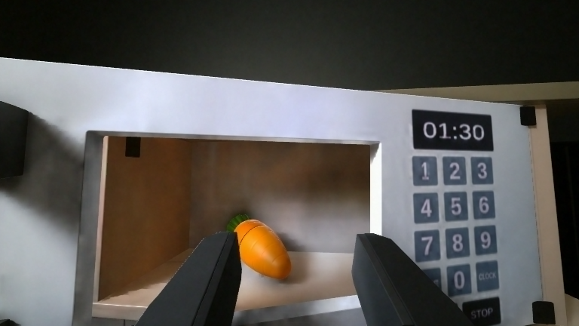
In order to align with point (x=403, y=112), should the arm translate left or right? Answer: right
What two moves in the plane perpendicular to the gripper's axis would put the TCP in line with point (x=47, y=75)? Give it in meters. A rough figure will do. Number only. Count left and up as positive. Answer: 0.09, 0.07
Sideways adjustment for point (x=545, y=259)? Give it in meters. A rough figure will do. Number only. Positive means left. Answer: -0.14
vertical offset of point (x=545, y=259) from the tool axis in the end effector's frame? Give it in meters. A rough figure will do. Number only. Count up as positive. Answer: -0.03
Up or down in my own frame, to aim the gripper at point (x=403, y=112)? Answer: up
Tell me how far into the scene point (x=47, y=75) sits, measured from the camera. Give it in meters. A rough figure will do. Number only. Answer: 0.07
